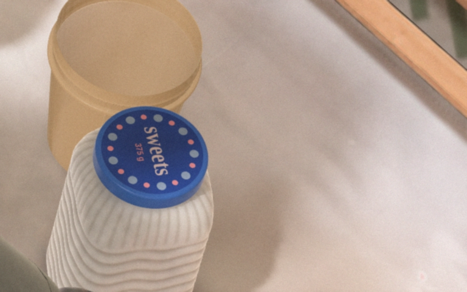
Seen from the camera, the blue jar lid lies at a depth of 4.3 feet.
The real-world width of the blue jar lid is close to 0.3 feet.
